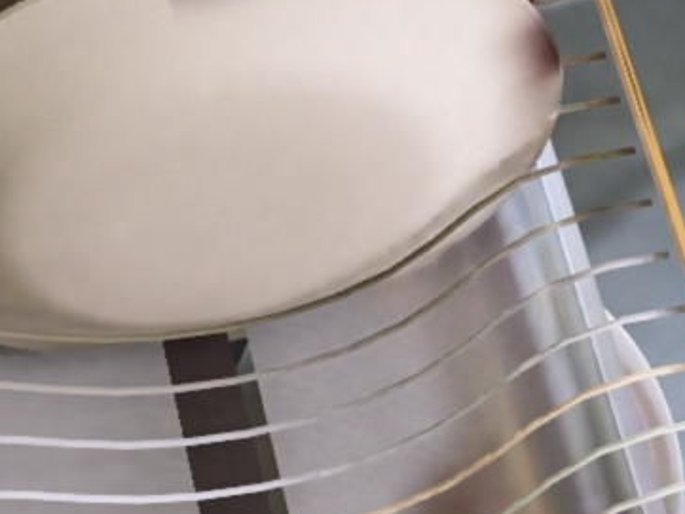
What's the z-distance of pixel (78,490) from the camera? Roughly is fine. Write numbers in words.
One hundred two centimetres.
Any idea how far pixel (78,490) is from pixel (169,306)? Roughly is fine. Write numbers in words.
Six centimetres.
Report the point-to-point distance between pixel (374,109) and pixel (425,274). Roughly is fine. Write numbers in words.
Eleven centimetres.
